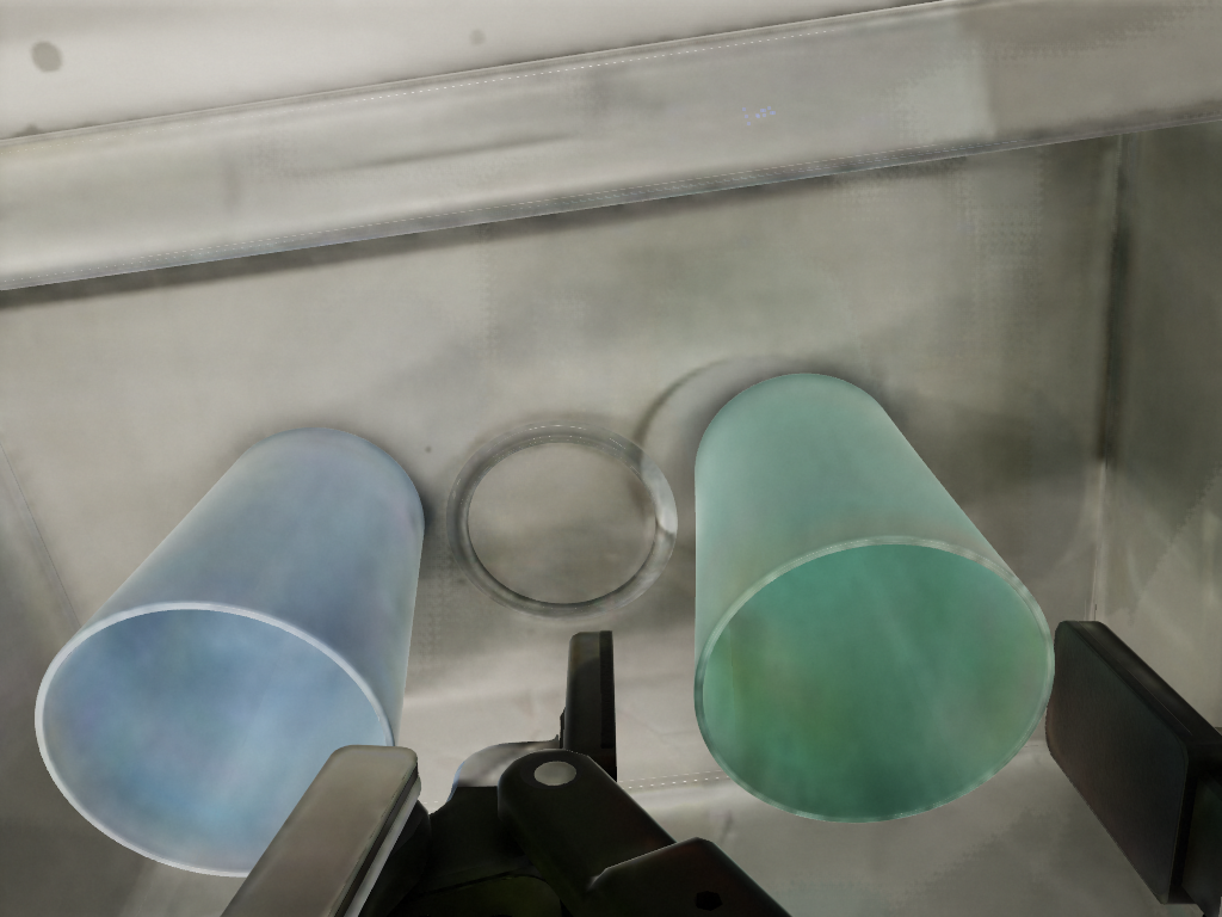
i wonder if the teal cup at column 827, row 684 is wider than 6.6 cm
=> No
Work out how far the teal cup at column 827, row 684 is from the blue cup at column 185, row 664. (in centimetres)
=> 10.8 cm
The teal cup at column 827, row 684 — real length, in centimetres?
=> 6.9 cm
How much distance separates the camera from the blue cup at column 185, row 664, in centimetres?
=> 18.5 cm
